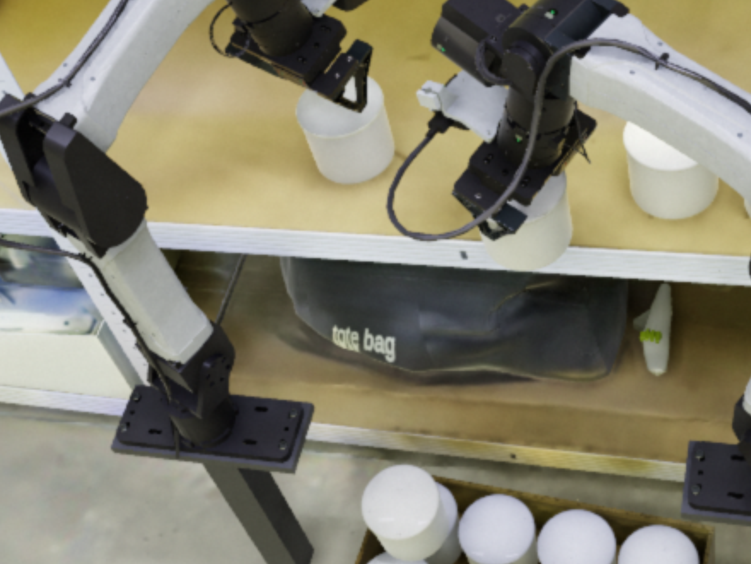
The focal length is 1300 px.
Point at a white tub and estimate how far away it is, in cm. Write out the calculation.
Location: (429, 547)
Endpoints: (389, 553), (448, 520)
Span in pixels = √((448 - 389)² + (553 - 520)²) = 68 px
Physical span ≈ 8.0 cm
Depth = focal length × physical span / span in pixels = 1300 × 8.0 / 68 = 152.9 cm
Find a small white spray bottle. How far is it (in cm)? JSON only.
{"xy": [654, 349], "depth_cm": 165.7}
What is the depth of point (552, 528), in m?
1.538
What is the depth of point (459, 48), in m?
1.051
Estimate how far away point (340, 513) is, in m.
1.699
